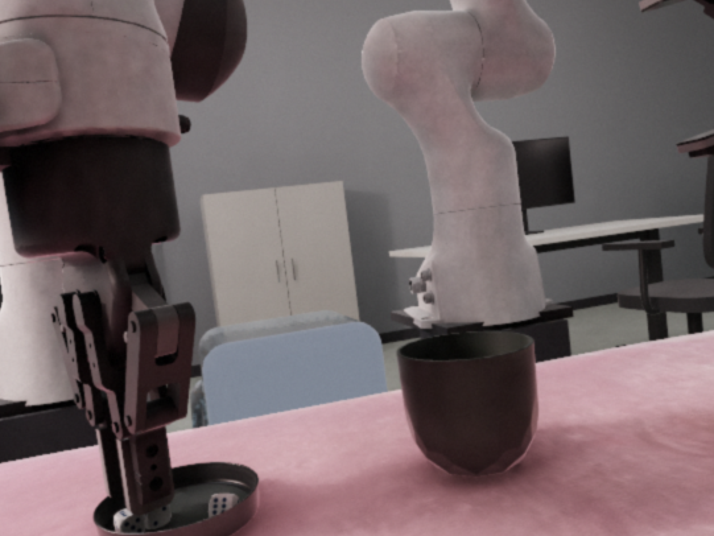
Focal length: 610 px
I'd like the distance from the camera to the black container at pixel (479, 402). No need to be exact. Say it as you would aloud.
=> thirty centimetres
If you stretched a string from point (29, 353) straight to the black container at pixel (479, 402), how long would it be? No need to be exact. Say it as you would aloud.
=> forty-nine centimetres
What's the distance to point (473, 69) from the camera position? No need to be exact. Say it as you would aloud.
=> seventy-three centimetres
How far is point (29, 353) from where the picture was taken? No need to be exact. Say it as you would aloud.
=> sixty centimetres
